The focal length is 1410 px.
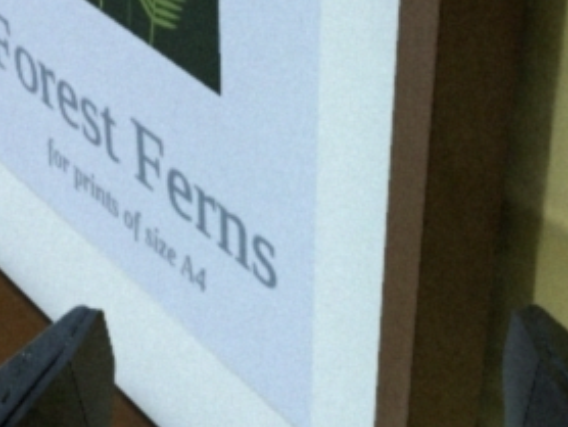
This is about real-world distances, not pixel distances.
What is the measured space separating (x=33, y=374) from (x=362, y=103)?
132 millimetres

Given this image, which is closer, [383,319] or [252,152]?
[383,319]

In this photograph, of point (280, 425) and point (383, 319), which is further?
point (280, 425)

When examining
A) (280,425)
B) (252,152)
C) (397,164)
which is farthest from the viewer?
(280,425)

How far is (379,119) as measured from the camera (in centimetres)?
24.4

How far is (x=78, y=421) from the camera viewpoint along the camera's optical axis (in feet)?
0.439

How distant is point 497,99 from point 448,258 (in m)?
0.028

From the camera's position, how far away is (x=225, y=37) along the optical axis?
276mm

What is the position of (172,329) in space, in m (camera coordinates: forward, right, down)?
(0.344, -0.027, 0.028)

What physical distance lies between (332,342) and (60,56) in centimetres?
10.5

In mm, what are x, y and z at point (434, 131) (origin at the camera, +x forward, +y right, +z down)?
(207, 22, -12)

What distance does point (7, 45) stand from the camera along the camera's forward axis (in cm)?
36.3

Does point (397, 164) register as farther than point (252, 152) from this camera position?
No

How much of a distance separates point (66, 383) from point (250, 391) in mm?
196

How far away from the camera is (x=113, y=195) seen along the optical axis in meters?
0.345

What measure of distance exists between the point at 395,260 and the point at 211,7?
77 mm

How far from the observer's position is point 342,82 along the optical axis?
249 millimetres

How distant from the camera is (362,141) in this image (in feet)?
0.821

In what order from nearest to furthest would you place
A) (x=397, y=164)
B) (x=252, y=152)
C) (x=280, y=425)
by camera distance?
1. (x=397, y=164)
2. (x=252, y=152)
3. (x=280, y=425)

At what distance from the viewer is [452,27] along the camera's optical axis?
0.198 meters

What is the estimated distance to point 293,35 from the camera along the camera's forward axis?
25.7 centimetres

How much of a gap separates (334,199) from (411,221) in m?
0.048

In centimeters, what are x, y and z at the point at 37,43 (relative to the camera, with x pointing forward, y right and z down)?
(34.8, -6.0, -4.1)
